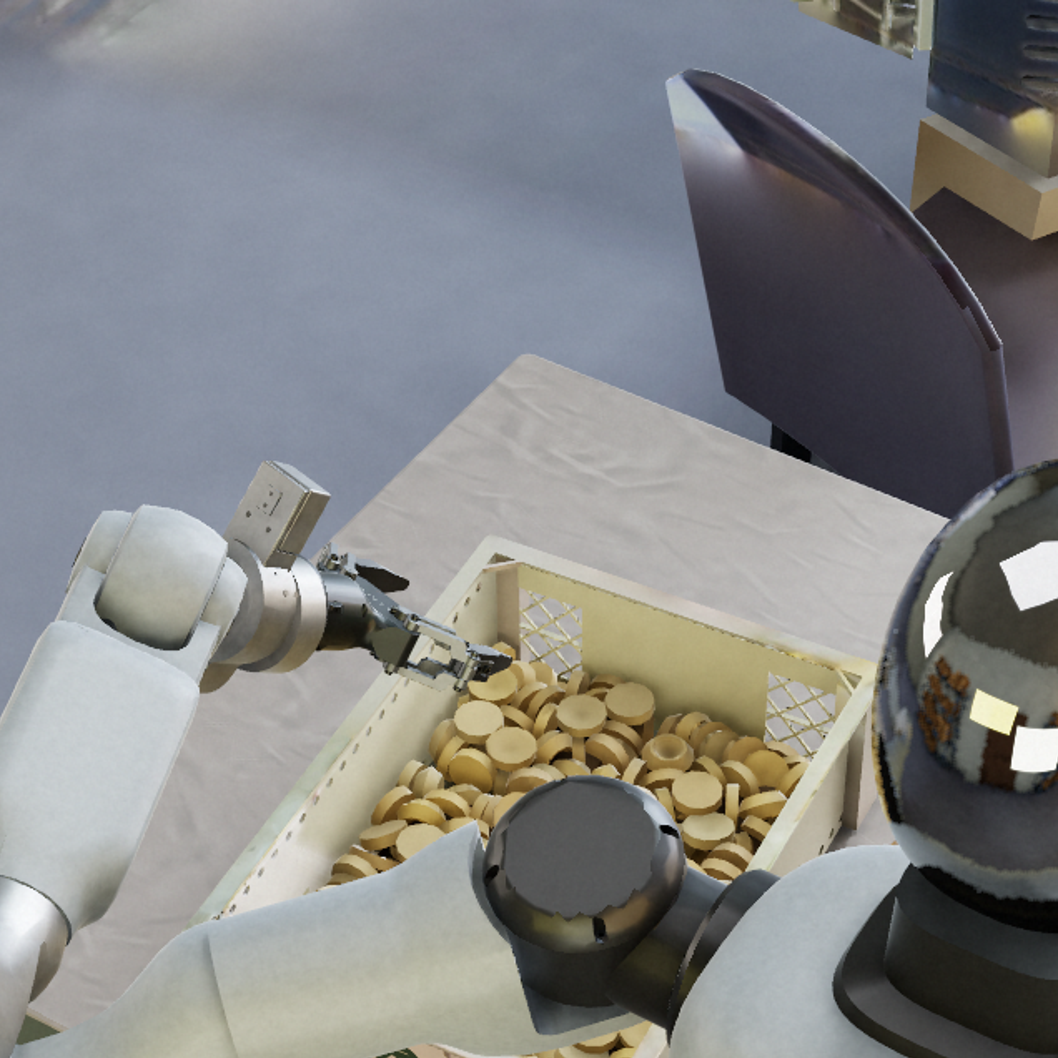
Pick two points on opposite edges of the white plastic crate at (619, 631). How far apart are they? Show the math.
True span ≈ 31.6 cm
Edges: (536, 549), (867, 811)
Apparent span = sqrt((867 - 536)^2 + (811 - 549)^2) = 422 px
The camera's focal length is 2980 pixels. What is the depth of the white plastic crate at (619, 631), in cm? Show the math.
Distance from the camera = focal length * true span / apparent span = 2980 * 31.6 / 422 = 223.1 cm
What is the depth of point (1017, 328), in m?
3.159
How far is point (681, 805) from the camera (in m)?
2.174
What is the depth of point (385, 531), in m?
2.474
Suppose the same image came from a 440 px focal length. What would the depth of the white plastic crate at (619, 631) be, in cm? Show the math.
Distance from the camera = focal length * true span / apparent span = 440 * 31.6 / 422 = 32.9 cm
